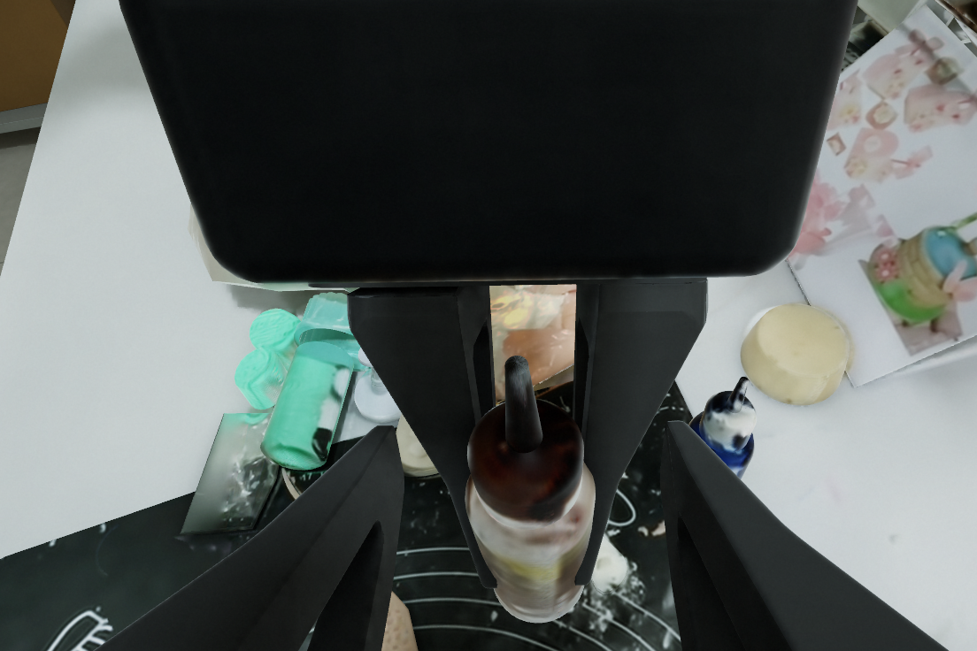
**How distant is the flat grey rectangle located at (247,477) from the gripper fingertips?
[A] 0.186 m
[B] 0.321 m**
B

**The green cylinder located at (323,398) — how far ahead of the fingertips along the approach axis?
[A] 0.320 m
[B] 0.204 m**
B

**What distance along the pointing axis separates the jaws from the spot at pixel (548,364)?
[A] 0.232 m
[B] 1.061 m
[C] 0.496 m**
A

